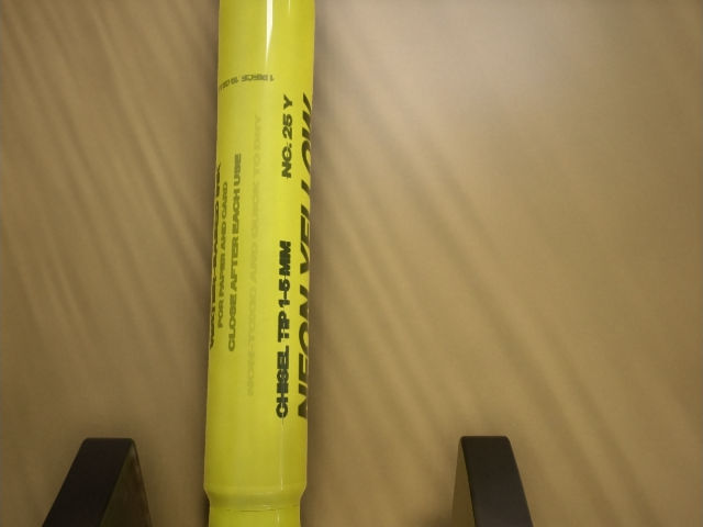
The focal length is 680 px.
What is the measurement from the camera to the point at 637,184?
5.29 inches

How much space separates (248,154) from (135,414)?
0.170ft

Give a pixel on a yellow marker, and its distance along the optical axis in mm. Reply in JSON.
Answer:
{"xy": [263, 205], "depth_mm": 113}

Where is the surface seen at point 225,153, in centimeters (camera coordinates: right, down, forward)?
(-2.2, -1.9, 11.7)

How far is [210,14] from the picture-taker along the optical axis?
0.453ft

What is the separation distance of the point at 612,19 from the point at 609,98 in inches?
0.69

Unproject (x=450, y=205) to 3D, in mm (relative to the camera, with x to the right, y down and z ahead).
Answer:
(19, -11, 132)

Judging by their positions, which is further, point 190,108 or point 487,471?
point 190,108

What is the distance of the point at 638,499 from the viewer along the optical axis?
0.406ft

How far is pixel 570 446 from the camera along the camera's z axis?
0.125 meters

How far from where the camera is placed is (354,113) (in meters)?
0.135

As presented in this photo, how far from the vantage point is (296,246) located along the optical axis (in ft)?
0.377

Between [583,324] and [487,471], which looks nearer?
[487,471]

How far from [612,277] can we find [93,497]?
9.8 centimetres

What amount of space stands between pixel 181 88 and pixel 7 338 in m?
0.058

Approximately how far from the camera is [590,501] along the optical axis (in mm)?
123

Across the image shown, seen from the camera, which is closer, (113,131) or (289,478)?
(289,478)

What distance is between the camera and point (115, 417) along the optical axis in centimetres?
12.4
